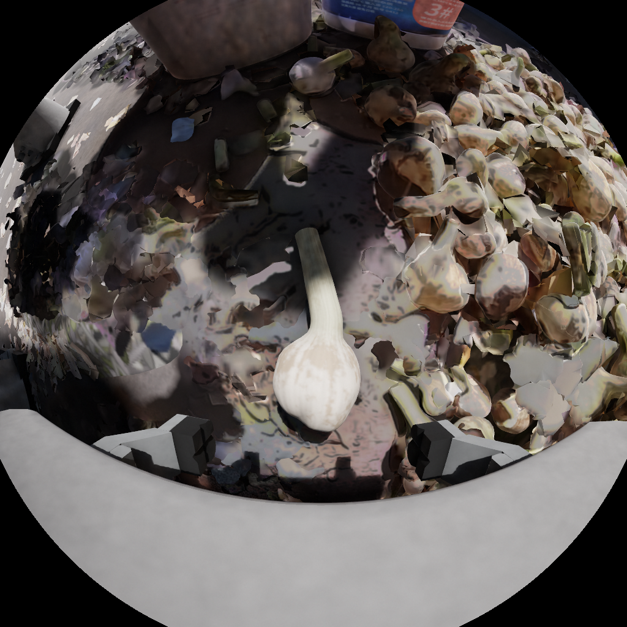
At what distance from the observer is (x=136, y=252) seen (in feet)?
0.573

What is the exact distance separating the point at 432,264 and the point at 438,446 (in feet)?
0.453

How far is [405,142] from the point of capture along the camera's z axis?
0.508 feet

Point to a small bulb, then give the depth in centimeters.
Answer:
(308, 69), 16.4 centimeters

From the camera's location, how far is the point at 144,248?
0.590ft

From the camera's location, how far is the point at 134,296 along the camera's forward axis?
0.183 metres

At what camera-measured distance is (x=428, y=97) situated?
6.65 inches

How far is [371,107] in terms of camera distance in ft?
0.585

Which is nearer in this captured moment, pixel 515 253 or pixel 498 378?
pixel 515 253

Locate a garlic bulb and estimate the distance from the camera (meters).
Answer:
(383,56), 0.166 meters

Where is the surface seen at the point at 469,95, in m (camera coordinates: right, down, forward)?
(0.178, -0.249, 0.146)

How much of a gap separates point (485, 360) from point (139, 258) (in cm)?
33.3

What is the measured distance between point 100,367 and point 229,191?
255mm

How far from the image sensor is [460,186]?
132 millimetres

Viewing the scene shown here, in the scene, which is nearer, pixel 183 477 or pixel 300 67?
pixel 300 67

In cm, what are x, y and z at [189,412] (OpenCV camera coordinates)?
(-13.1, 10.4, 21.3)

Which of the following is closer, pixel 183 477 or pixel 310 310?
pixel 310 310

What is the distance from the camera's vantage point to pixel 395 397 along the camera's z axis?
0.196m

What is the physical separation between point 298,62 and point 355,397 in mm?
352
